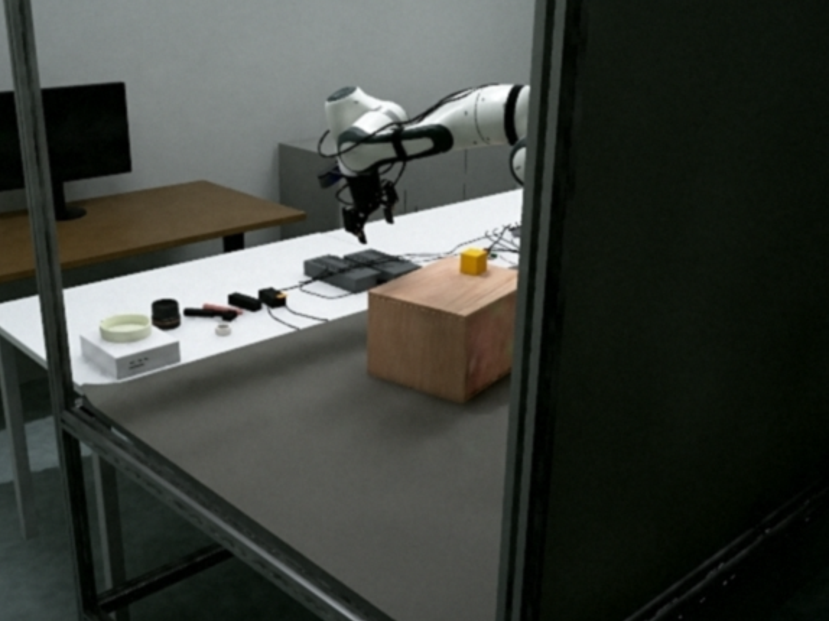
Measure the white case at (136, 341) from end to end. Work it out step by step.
True size ≈ 20.6 cm
Endpoints: (83, 357), (165, 333)
Size in pixels = √((165 − 83)² + (357 − 333)²) = 85 px
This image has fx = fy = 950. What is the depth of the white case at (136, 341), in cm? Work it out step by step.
Distance = focal length × true size / size in pixels = 950 × 20.6 / 85 = 230.2 cm
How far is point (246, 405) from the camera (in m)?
2.061
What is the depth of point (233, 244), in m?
3.903
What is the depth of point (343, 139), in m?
1.880
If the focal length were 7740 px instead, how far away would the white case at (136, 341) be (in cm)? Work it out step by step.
Distance = focal length × true size / size in pixels = 7740 × 20.6 / 85 = 1875.8 cm
